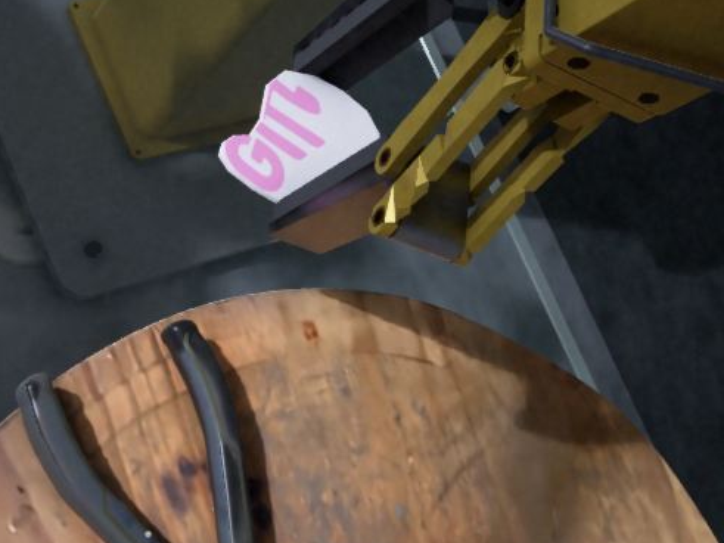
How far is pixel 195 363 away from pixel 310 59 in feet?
0.37

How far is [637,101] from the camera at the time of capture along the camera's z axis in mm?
289

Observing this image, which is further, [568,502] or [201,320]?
[568,502]

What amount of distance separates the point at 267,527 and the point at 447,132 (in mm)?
157

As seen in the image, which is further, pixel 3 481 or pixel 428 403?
pixel 428 403

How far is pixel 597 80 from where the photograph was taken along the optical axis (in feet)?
0.93

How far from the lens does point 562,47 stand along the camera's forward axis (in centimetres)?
27.2

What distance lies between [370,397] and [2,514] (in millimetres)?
138

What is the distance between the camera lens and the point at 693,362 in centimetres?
167.8

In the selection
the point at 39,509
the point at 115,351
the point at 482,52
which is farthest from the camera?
the point at 115,351

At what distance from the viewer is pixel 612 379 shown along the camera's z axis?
5.204ft

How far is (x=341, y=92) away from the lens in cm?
42.7

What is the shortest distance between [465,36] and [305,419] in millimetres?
1315

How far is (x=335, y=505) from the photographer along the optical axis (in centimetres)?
41.0

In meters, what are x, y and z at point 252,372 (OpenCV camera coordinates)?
(-0.038, 0.035, 0.411)

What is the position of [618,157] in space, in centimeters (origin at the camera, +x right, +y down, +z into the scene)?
(37.7, -16.8, 174.3)

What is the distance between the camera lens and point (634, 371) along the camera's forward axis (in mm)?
1613
